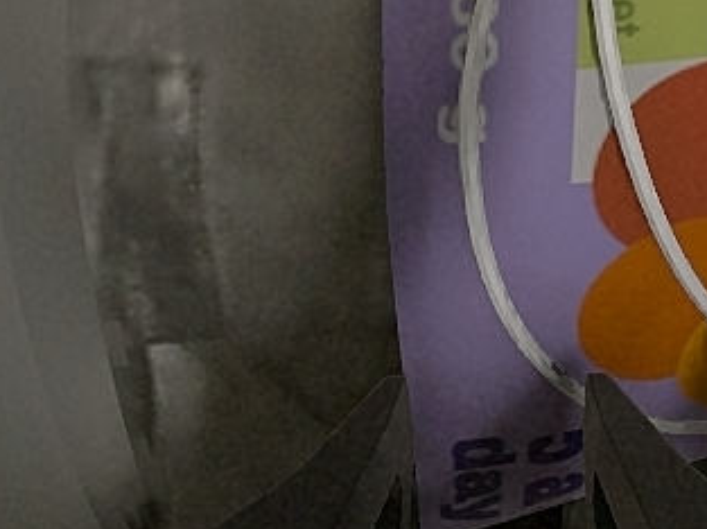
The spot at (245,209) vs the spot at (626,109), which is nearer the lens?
the spot at (626,109)

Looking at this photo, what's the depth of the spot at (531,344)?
about 11.8 centimetres

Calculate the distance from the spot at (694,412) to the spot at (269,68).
about 9.8 centimetres

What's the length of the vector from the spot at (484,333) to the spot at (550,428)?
about 2.5 centimetres

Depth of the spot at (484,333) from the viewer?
about 12.1 centimetres

